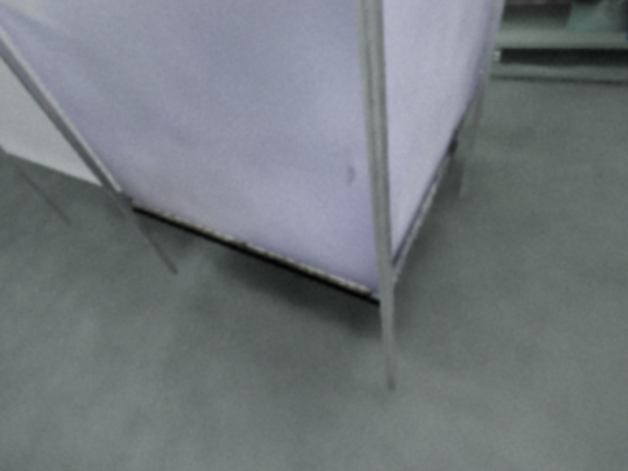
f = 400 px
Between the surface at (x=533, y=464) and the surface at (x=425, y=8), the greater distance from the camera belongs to the surface at (x=533, y=464).
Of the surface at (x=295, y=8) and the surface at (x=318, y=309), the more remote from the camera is the surface at (x=318, y=309).
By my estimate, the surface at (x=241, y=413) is 1.88 meters from the camera.
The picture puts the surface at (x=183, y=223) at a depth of 1.63 meters.
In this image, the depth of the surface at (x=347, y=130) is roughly 0.81 meters.
